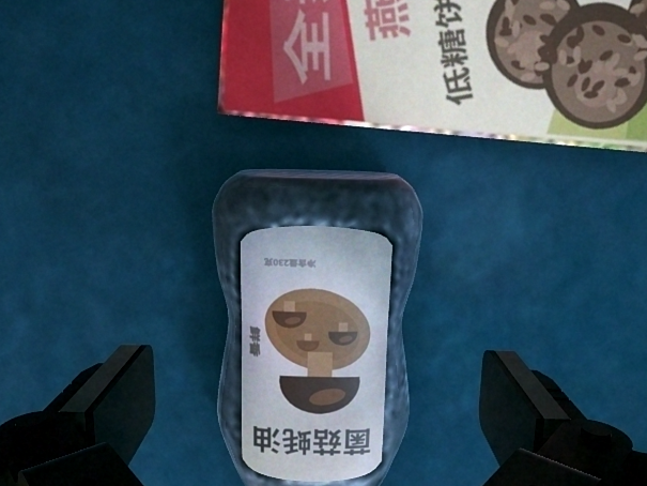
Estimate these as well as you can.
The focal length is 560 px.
Compute the norm of the vector from the dark sauce bottle @ (334, 282) to the surface at (342, 89).
around 2.3 inches

Say whether the dark sauce bottle @ (334, 282) is located less than 5 inches from the camera that shot this.
no

Camera-to-surface at (342, 89) range?
around 6.6 inches

Between the surface at (237, 410) and the surface at (512, 130), what's the distance?
around 4.9 inches

What's the depth to the surface at (616, 99)?
around 6.6 inches

camera to the surface at (543, 80) distance pls
around 6.5 inches

Can you estimate how far the surface at (422, 35) is from the surface at (543, 80)?
around 1.5 inches

